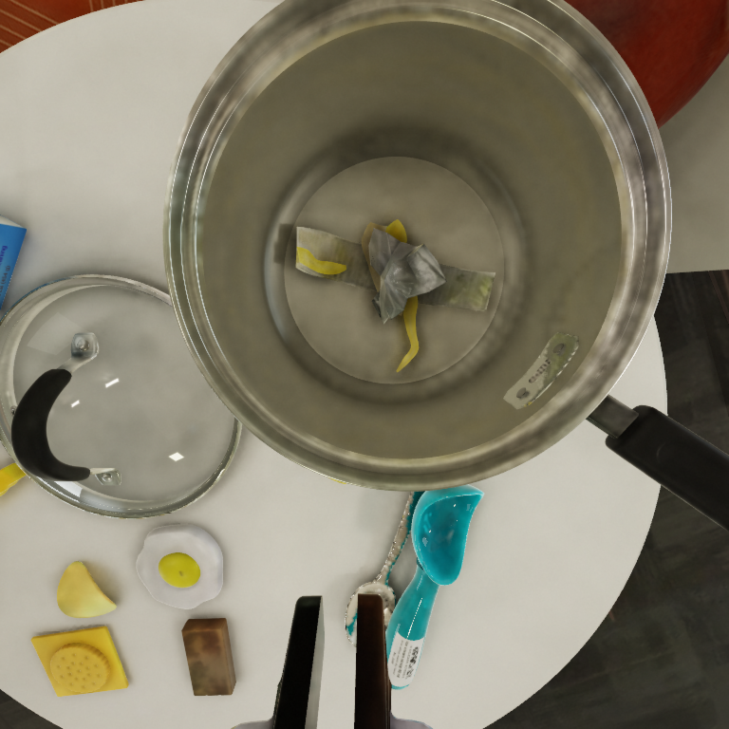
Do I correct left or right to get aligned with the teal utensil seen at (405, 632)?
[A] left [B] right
B
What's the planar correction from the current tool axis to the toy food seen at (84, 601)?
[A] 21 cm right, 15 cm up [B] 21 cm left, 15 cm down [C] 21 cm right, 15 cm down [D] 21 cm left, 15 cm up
B
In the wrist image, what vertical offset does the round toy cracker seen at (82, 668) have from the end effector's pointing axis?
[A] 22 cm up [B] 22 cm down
B
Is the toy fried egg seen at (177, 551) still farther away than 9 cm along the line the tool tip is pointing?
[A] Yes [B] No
A
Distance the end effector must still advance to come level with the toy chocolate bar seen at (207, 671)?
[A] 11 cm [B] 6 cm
A
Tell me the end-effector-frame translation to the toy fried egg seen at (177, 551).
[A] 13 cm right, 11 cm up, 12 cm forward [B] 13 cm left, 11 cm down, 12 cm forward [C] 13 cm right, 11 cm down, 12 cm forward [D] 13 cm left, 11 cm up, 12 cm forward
B
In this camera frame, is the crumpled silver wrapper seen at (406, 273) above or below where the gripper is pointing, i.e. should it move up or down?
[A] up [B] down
A
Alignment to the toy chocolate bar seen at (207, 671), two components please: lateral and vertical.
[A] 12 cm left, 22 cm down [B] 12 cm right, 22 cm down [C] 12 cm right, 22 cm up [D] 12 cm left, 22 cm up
A
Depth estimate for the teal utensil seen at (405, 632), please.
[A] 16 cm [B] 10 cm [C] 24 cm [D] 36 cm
C
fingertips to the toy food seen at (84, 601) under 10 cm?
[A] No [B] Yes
A
